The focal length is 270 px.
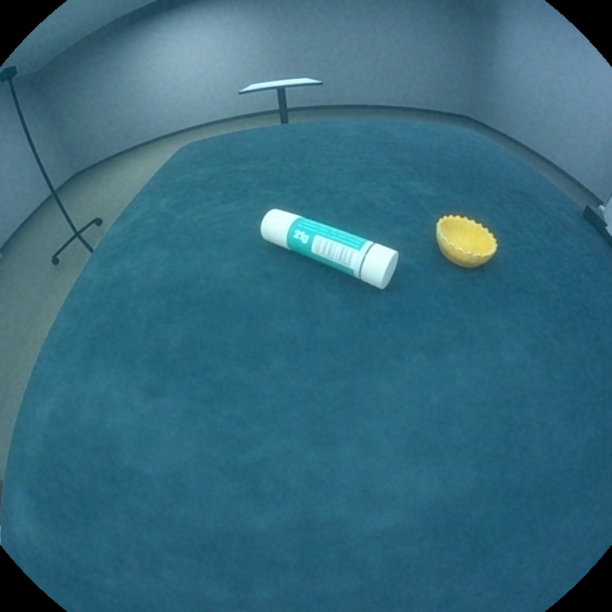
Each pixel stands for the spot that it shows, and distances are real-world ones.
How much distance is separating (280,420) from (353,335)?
5.8 centimetres

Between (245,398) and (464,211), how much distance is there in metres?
0.243

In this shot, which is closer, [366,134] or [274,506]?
[274,506]

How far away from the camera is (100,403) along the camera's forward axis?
118 mm

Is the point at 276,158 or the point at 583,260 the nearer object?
the point at 583,260

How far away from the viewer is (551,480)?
71 millimetres

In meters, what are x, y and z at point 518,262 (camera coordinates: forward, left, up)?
(0.166, -0.171, 0.035)

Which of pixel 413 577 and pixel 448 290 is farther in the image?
pixel 448 290

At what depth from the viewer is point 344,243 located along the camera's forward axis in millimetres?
151

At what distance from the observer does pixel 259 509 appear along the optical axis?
86 mm

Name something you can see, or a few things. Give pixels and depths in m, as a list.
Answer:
- yellow fluted cup (470,241): 0.165 m

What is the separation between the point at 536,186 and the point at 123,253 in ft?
1.774

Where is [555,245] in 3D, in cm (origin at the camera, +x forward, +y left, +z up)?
(17.9, -24.8, 6.1)

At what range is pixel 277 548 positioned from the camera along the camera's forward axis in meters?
0.075

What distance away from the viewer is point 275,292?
0.162 meters

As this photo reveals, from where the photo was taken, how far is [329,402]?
116mm

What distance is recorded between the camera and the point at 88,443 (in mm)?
101

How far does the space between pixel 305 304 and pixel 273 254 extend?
0.053 m
